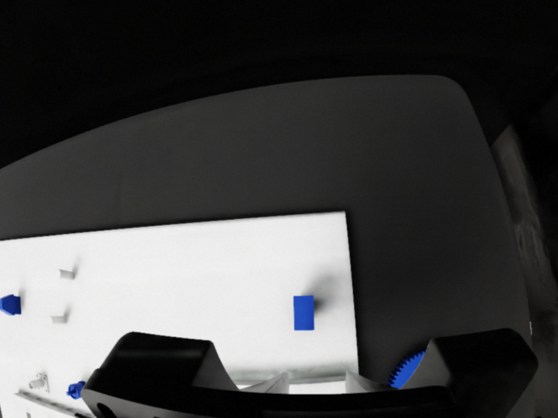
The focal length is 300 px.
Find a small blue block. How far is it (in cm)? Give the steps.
Location: (299, 306)
Edge pixels: (303, 295), (304, 330)
Size in pixels = √((304 - 303)² + (330 - 295)²) = 35 px
True size ≈ 2.0 cm
Distance from the camera = focal length × true size / size in pixels = 300 × 2.0 / 35 = 17.1 cm
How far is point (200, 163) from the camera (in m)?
0.229
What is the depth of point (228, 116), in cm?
23.9
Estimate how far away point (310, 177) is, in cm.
22.3
